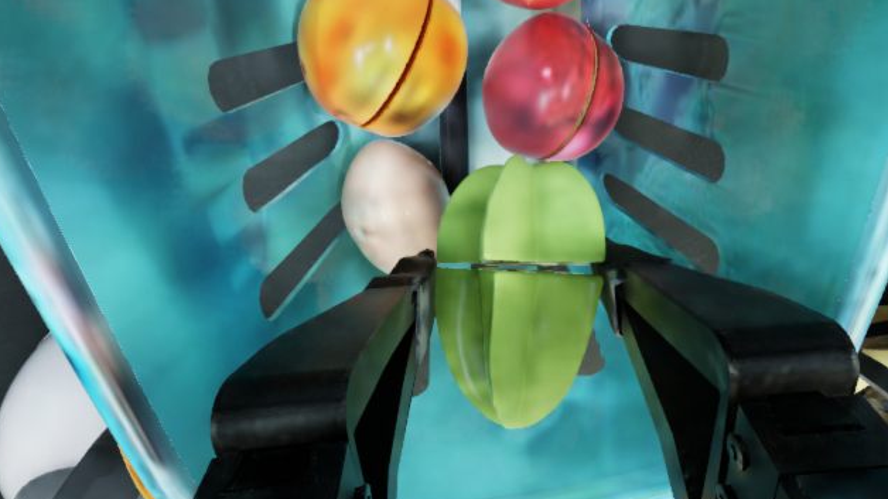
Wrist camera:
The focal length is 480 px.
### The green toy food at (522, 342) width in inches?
1.6 inches

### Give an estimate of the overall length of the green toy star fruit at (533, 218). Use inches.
1.8 inches

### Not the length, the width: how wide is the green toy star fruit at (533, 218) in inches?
1.2 inches

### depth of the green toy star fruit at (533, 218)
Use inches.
5.2 inches

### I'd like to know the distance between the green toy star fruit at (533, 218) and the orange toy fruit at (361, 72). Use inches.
2.8 inches

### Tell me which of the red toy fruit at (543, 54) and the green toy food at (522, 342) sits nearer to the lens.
the green toy food

